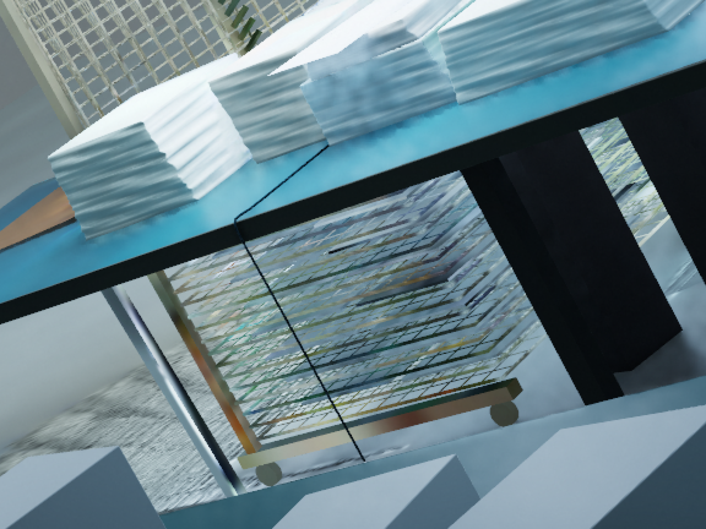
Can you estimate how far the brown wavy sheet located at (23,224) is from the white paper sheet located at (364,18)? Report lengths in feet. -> 3.3 feet
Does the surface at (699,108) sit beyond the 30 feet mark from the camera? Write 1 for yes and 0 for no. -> 0
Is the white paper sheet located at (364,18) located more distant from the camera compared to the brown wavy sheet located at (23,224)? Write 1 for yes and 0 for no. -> 0
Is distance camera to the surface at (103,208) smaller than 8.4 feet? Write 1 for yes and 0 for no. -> 0
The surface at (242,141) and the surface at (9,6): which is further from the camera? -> the surface at (9,6)
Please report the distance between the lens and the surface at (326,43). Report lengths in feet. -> 15.0 feet
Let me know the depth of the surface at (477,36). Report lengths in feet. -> 14.2 feet
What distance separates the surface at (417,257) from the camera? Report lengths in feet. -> 18.3 feet
